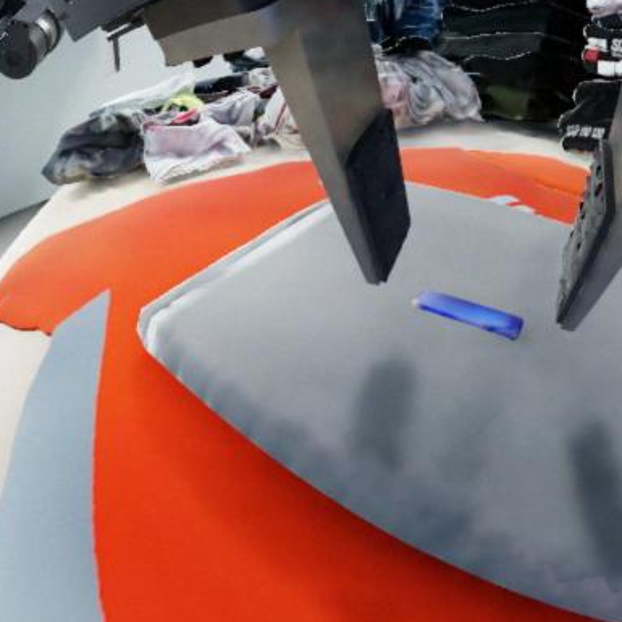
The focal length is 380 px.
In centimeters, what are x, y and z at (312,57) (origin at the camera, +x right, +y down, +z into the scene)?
(-0.1, -4.1, 5.2)

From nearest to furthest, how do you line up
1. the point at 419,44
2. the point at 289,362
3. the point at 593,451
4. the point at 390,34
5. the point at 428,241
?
the point at 593,451, the point at 289,362, the point at 428,241, the point at 419,44, the point at 390,34

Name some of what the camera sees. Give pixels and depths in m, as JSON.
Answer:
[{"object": "folded dark garment", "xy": [490, 46], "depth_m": 0.441}, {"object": "grey crumpled garment", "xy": [115, 149], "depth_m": 0.426}, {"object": "small blue block", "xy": [498, 325], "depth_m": 0.110}, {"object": "white garment", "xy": [167, 133], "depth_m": 0.408}]

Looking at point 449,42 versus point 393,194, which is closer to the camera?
point 393,194

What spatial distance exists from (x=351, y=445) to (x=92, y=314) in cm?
16.5

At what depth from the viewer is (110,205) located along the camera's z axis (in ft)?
1.147

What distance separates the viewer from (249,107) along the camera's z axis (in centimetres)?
45.5

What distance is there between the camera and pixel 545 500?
6.5cm

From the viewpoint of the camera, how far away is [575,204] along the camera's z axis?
23.7cm

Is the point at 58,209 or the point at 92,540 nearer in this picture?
the point at 92,540

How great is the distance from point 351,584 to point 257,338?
0.251ft

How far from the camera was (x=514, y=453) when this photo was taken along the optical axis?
7.6cm

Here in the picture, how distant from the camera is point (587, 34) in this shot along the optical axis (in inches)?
10.75

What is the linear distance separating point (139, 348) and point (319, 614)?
0.128m

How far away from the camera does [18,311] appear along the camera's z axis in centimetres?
19.5

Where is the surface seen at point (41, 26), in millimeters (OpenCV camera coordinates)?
(-336, -307, 269)

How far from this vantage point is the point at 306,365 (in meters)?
0.106
